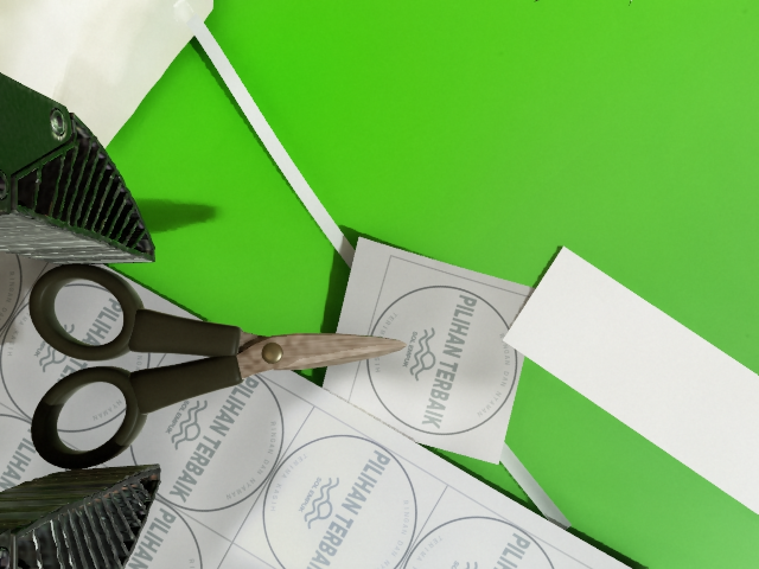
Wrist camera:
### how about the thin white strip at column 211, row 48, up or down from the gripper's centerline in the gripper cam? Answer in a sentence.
Seen from the hand camera, aiming at the thin white strip at column 211, row 48 calls for a shift up.

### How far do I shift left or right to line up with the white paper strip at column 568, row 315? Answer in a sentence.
The left/right displacement of the white paper strip at column 568, row 315 relative to the tool tip is 123 millimetres to the right.

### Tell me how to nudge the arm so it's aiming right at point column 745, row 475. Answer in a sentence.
To aim the arm at point column 745, row 475, jog it 176 millimetres to the right and 35 millimetres down.

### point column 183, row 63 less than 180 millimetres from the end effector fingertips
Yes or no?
Yes

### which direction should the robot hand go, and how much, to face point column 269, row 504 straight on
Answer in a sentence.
To point right at point column 269, row 504, I need to shift 31 millimetres to the right and 43 millimetres down.

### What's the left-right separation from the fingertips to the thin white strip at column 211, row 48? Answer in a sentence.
The left/right gap between the gripper fingers and the thin white strip at column 211, row 48 measures 10 millimetres to the right.

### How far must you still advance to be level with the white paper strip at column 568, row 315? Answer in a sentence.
Along the tool axis, the white paper strip at column 568, row 315 sits beyond the tool tip by 54 millimetres.

